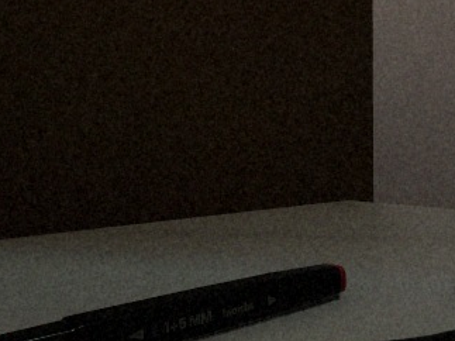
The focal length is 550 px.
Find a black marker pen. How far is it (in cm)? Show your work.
Position in the image: (209, 309)
Endpoints: (173, 293), (185, 340)
Apparent size = sqrt((185 - 173)^2 + (340 - 293)^2) = 49 px
Real size ≈ 1.7 cm
Distance from the camera = focal length * real size / apparent size = 550 * 1.7 / 49 = 19.1 cm
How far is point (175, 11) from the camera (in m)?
0.712
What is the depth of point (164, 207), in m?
0.713
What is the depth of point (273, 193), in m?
0.818
